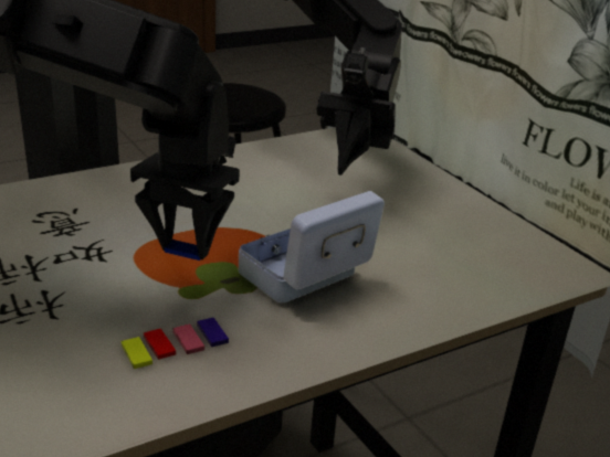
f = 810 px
1. The box @ column 340, row 241 — depth?
924 millimetres
2. please estimate depth for pixel column 106, row 257
1026 millimetres
3. What's the camera depth reading for pixel column 16, row 444?
730 millimetres
4. Depth comparison between pixel column 157, row 395 and pixel column 378, row 437: which is farther?
pixel column 378, row 437
5. What's the distance to pixel column 123, row 60 from the camera position?
749 millimetres
6. Pixel column 230, row 279 — depth?
999 millimetres
7. depth of pixel column 182, row 193
848 millimetres
